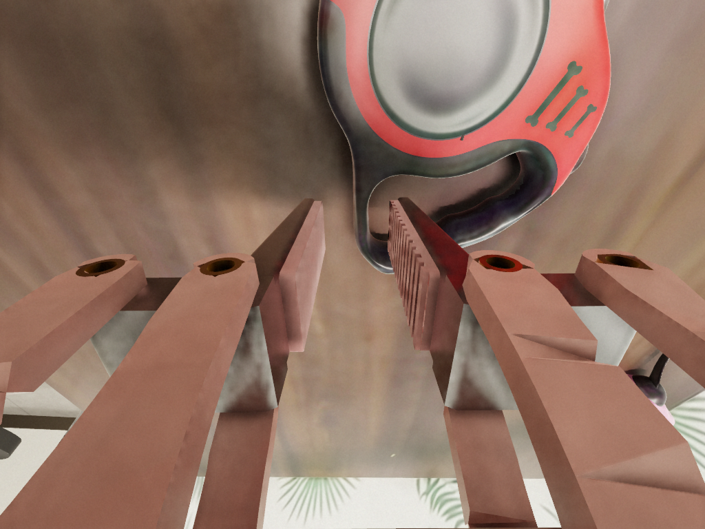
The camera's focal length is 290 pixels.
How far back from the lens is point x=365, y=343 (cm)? roughly 21.8 centimeters
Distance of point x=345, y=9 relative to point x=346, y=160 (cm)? roughly 5.7 centimeters
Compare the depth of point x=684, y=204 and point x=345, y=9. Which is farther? point x=684, y=204
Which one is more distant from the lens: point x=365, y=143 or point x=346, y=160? point x=346, y=160
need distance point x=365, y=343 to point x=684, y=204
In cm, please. roughly 19.4 centimeters
